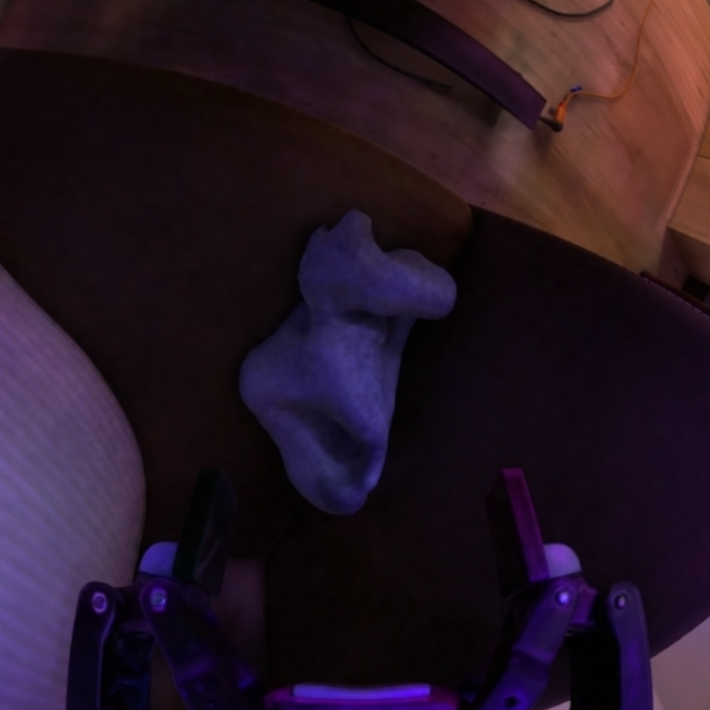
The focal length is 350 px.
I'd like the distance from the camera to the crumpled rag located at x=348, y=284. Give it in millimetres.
Close to 164 millimetres.
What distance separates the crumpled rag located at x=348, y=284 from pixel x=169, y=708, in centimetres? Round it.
About 48 centimetres.
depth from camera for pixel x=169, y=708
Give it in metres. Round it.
I'd say 0.21 metres.
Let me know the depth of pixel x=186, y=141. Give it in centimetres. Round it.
Looks like 16 centimetres.
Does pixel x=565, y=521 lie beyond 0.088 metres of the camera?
yes
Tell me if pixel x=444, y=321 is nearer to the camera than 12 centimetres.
no
